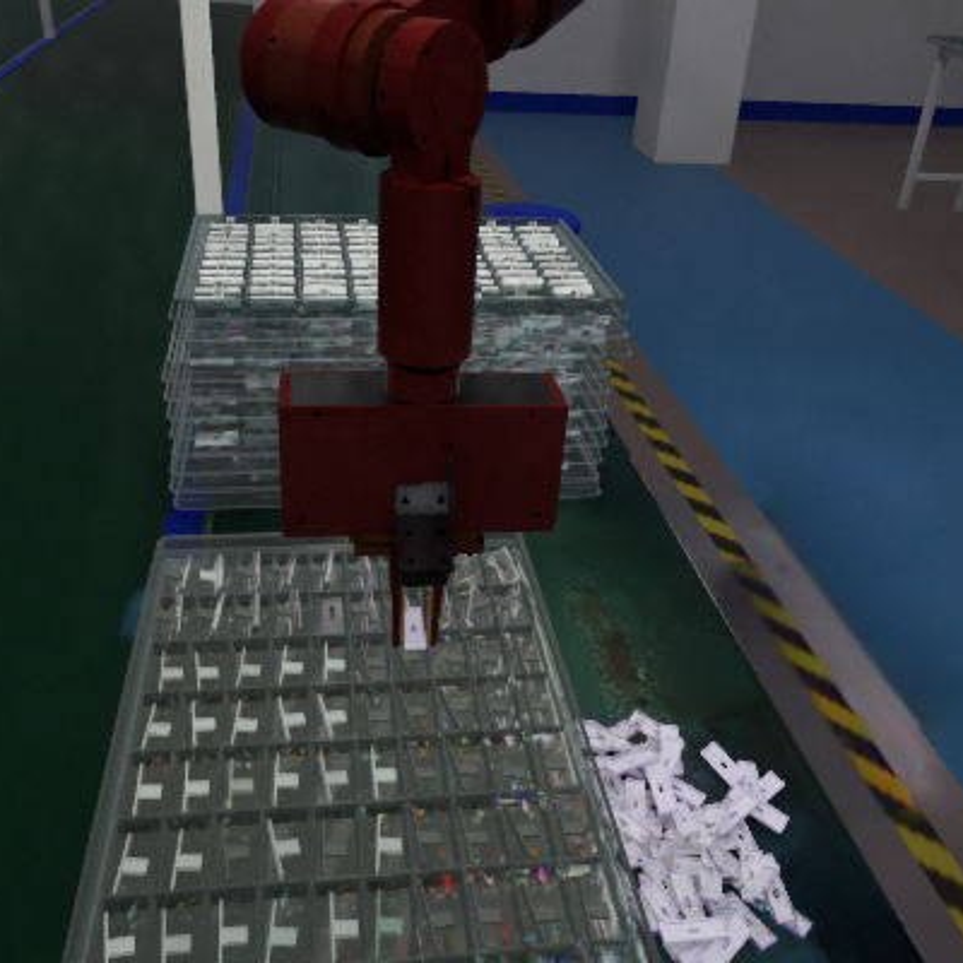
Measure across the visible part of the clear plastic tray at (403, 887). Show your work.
True size ≈ 24.7 cm
Edge pixels: (111, 747), (592, 747)
Size in pixels = 592 - 111 = 481 px
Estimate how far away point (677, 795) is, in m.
0.635
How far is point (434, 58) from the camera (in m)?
0.429
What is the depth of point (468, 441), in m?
0.511
